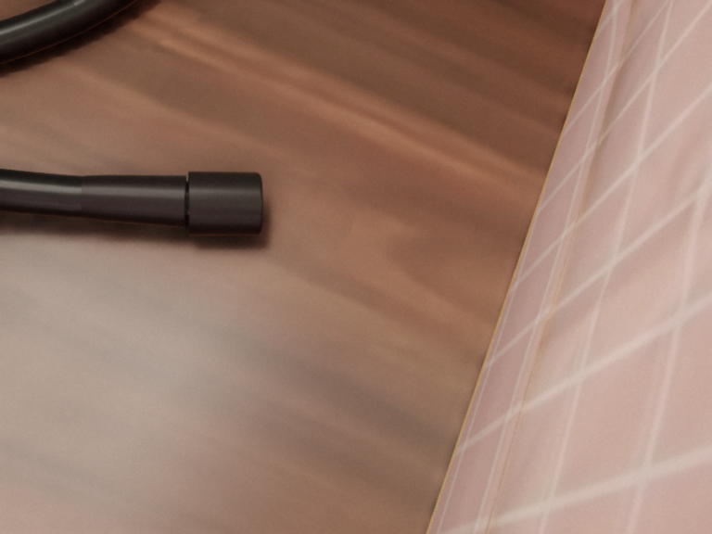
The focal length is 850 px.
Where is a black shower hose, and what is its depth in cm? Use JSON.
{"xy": [133, 200], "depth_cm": 28.5}
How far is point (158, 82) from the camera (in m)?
0.327
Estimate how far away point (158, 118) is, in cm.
32.2
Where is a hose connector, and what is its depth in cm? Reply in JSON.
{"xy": [231, 191], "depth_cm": 29.0}
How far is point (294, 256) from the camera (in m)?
0.310
